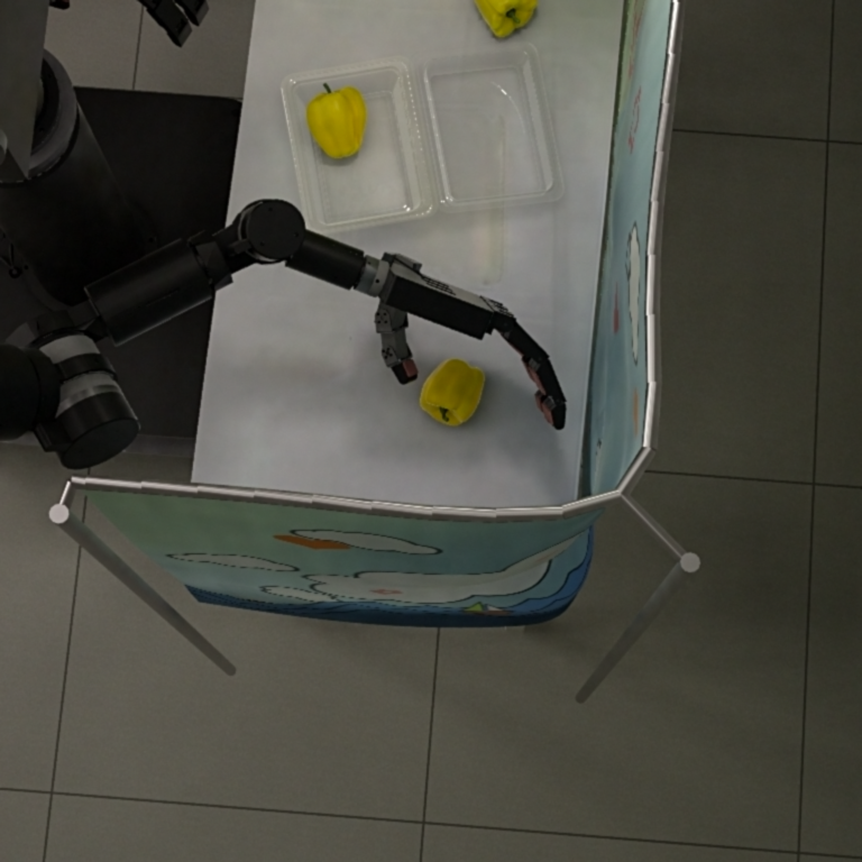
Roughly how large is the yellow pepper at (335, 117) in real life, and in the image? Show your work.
Real span ~ 8.7 cm
Endpoints: (330, 156), (340, 89)
Apparent span = sqrt((340 - 330)**2 + (156 - 89)**2) = 68 px
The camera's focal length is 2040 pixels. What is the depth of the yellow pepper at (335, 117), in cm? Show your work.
Distance = focal length * real span / apparent span = 2040 * 8.7 / 68 = 261.0 cm
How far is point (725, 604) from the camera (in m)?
3.345
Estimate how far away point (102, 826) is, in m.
3.277
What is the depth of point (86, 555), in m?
3.369
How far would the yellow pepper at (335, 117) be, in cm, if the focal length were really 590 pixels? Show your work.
Distance = focal length * real span / apparent span = 590 * 8.7 / 68 = 75.5 cm
